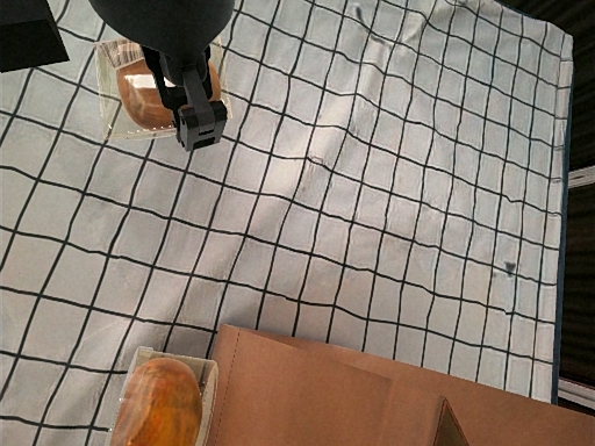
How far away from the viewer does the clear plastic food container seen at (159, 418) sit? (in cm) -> Around 23.7 centimeters
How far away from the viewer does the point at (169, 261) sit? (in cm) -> Around 33.1 centimeters
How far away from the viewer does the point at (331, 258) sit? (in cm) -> Around 37.5 centimeters
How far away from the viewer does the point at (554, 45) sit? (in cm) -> Around 51.6 centimeters
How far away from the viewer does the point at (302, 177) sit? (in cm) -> Around 36.7 centimeters
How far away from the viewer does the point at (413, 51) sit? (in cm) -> Around 44.3 centimeters
